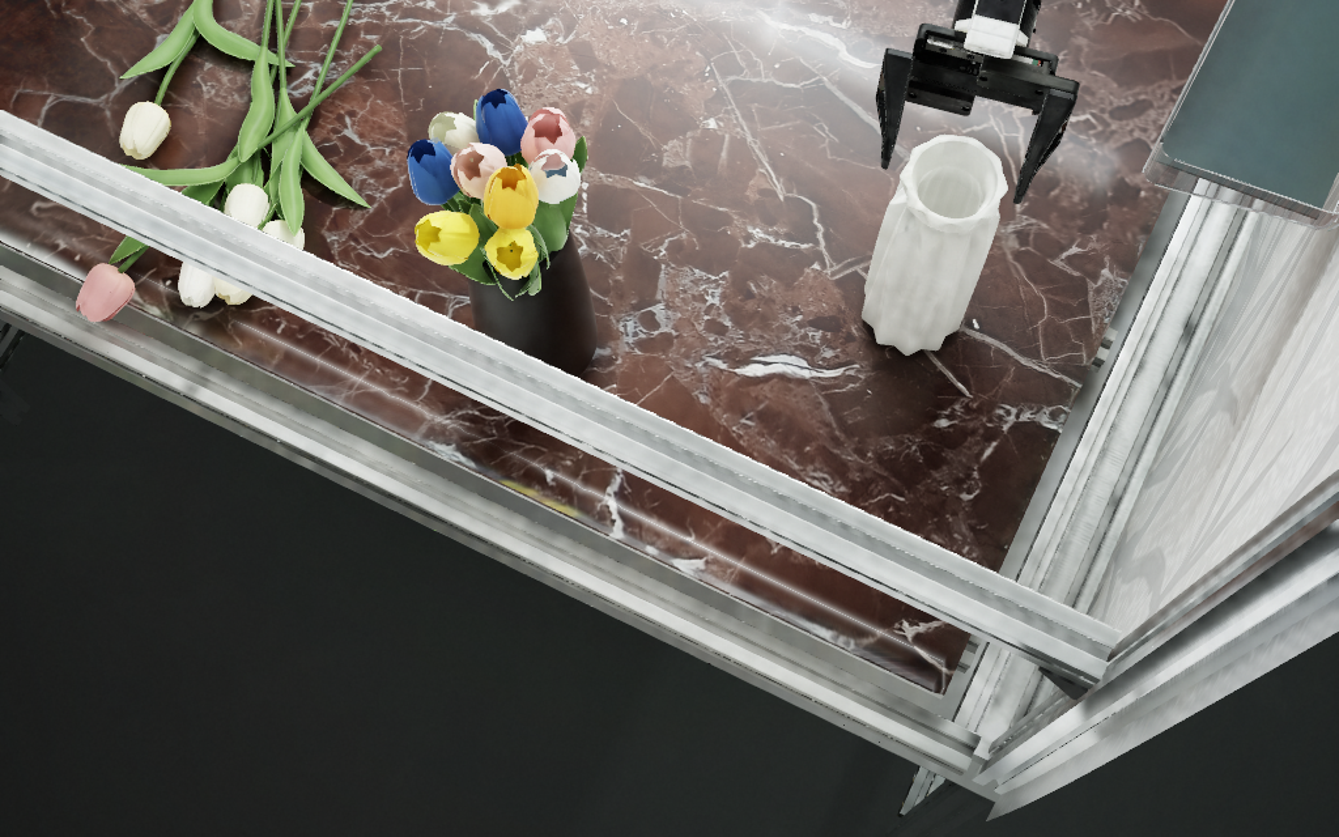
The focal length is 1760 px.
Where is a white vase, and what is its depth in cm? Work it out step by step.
Location: (948, 246)
Edge pixels: (881, 225), (984, 263)
Apparent size = √((984 − 881)² + (263 − 225)²) = 110 px
Physical size ≈ 7.9 cm
Distance = focal length × physical size ÷ apparent size = 1760 × 7.9 ÷ 110 = 126.4 cm
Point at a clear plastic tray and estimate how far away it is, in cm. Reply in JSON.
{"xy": [1295, 211], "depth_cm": 107.0}
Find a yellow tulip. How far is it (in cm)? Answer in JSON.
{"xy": [521, 262], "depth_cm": 115.3}
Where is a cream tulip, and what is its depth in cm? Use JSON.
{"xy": [152, 128], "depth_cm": 145.7}
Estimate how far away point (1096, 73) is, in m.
1.505
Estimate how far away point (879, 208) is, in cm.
146.7
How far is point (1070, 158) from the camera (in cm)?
148.0
